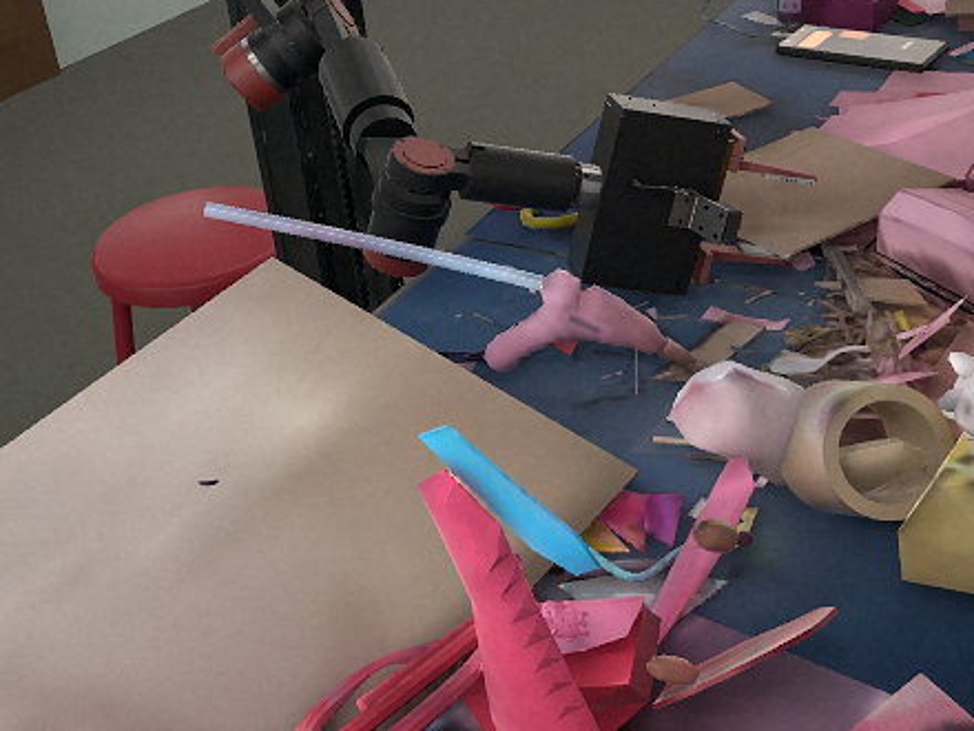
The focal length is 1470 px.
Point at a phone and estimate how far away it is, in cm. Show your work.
Location: (873, 45)
Opposite edges: (785, 39), (938, 58)
Apparent size = sqrt((938 - 785)^2 + (58 - 39)^2) = 154 px
Physical size: about 16.0 cm
Depth = focal length * physical size / apparent size = 1470 * 16.0 / 154 = 152.7 cm
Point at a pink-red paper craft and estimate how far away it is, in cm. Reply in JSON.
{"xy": [627, 652], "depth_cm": 71.4}
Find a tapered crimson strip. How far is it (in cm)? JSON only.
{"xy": [519, 676], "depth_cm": 64.3}
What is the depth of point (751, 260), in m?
1.15
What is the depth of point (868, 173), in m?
1.24
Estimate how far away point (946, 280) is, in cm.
108.1
